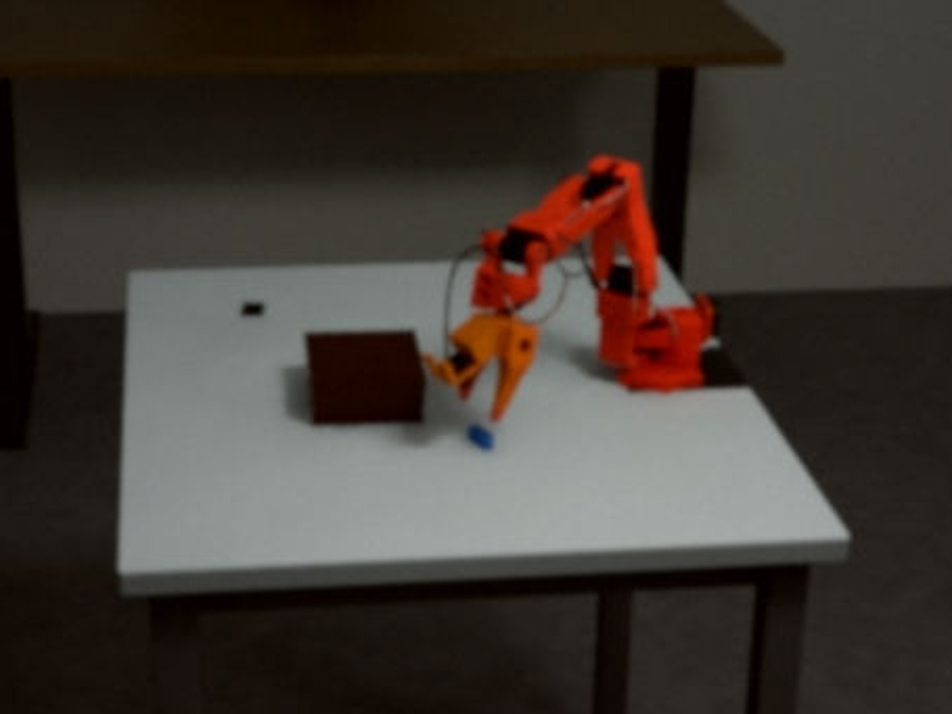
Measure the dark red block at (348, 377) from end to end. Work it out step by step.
Physical size ≈ 12.0 cm
Endpoints: (305, 379), (426, 375)
Apparent size = √((426 - 305)² + (379 - 375)²) = 121 px
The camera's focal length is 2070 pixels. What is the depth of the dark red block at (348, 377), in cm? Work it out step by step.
Depth = focal length × physical size / apparent size = 2070 × 12.0 / 121 = 205.3 cm
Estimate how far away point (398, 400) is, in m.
2.063
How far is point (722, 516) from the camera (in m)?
1.898
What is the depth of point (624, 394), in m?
2.158
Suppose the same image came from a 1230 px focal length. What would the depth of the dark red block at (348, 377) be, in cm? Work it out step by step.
Depth = focal length × physical size / apparent size = 1230 × 12.0 / 121 = 122.0 cm
